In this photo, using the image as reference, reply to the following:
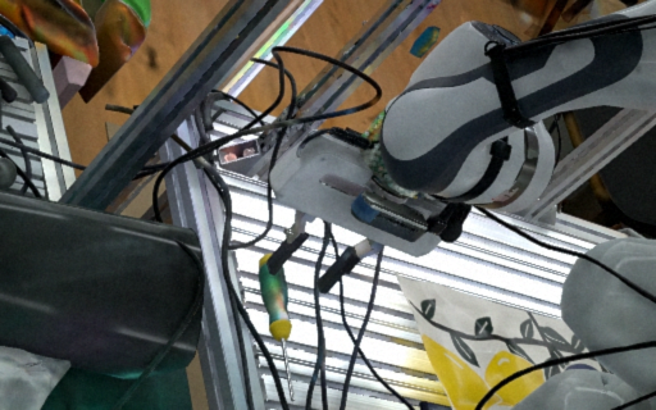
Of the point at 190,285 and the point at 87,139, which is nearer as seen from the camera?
the point at 190,285

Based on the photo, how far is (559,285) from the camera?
199.2cm

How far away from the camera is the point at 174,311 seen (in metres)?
1.441

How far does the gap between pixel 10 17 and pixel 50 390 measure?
28.09 inches

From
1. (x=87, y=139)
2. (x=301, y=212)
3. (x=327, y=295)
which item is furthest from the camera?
(x=87, y=139)

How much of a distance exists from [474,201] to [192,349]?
30.4 cm

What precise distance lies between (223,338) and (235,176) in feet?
0.789

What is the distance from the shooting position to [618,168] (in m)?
3.266

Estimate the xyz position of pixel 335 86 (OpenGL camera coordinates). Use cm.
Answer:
(0.7, 12.6, -161.1)

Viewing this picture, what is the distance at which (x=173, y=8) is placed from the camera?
11.173 ft

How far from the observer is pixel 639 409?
1367mm

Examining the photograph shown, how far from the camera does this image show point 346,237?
5.743 ft

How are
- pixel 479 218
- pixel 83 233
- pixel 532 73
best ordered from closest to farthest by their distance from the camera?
1. pixel 532 73
2. pixel 83 233
3. pixel 479 218

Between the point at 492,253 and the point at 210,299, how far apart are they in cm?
50.3

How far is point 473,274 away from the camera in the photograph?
1867 millimetres

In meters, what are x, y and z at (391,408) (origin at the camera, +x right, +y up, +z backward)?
(0.067, -0.215, -1.613)

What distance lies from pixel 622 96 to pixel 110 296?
49.7 centimetres

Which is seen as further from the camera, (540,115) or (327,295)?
(327,295)

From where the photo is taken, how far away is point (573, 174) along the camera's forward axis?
197.2 cm

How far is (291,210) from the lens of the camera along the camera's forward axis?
1716mm

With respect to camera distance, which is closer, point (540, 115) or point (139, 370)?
point (540, 115)

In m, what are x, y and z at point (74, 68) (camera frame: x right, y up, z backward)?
(-0.317, 0.171, -1.904)

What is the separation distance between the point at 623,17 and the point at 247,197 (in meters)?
0.563
